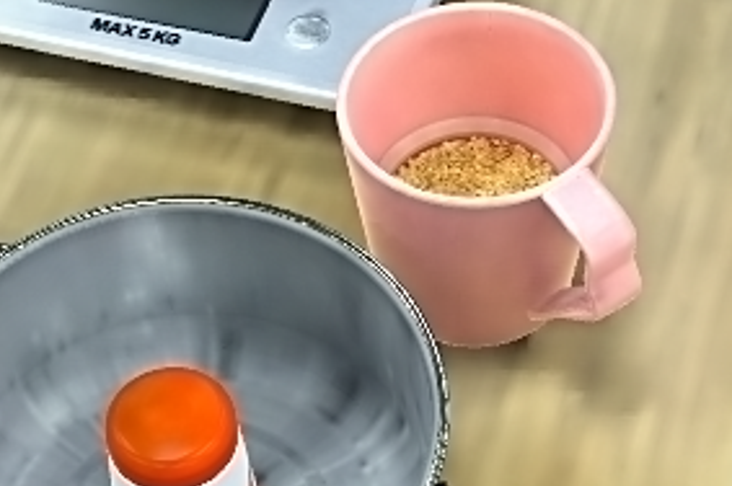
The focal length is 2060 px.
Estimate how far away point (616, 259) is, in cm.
45.2
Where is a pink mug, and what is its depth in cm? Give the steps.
Pixel: (417, 65)
Opposite edges: (450, 2), (532, 330)
Span in pixels = √((532 - 450)² + (330 - 2)²) = 338 px
True span ≈ 8.2 cm
Depth = focal length × true span / span in pixels = 2060 × 8.2 / 338 = 50.0 cm
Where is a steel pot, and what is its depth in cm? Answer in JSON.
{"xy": [215, 298], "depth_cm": 50.3}
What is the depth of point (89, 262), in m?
0.487
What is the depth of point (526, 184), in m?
0.504
